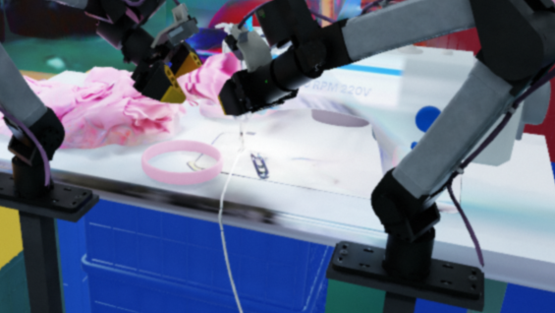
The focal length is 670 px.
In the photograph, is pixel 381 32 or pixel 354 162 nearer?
pixel 381 32

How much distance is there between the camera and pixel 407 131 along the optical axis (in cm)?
119.1

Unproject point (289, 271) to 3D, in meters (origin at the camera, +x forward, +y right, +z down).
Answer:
(1.514, 0.025, 0.257)

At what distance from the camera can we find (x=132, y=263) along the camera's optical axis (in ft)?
5.331

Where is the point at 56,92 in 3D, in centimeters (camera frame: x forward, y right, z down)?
(138.2, -47.0, -13.8)

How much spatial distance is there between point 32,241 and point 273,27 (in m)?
0.561

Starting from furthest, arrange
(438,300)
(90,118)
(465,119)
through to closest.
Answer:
(90,118), (438,300), (465,119)

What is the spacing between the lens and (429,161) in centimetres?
87.3

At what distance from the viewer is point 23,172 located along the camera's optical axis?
105.8 centimetres

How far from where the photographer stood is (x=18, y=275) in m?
1.749

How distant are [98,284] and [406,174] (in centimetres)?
105.0

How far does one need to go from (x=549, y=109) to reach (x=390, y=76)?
604 mm

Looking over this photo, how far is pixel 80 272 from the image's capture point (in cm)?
174.7

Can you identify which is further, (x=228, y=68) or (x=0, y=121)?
(x=0, y=121)

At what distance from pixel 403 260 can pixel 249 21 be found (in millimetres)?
542

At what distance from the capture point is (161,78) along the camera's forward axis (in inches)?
41.79

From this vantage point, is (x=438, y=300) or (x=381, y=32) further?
(x=438, y=300)

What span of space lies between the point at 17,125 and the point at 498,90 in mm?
703

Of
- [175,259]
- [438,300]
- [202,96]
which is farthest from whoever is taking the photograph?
[175,259]

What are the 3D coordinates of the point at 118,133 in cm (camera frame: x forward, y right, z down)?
(132.1, -32.0, -4.7)

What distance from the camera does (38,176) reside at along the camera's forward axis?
107.0cm

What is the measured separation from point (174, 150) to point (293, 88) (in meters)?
0.412

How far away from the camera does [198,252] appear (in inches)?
61.32
